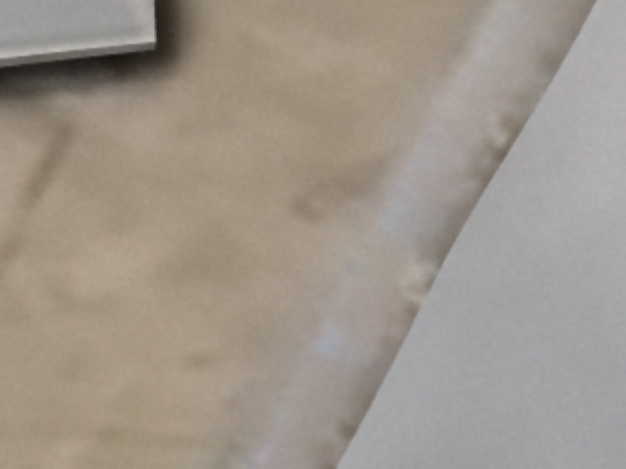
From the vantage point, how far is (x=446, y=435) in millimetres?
1162

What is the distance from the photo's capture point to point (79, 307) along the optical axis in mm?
1192

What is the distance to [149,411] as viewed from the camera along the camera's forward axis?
3.862ft

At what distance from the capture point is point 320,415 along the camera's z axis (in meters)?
1.177

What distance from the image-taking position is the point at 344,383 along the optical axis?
1.182m

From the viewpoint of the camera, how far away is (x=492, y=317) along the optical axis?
1.178m

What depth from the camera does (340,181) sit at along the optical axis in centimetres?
121.1

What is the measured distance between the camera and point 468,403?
3.824ft

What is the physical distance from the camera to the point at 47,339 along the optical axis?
1.187 metres

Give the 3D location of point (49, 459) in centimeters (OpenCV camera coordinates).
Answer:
(-6.0, 5.2, 117.0)

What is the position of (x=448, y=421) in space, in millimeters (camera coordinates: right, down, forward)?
(31, 43, 1164)
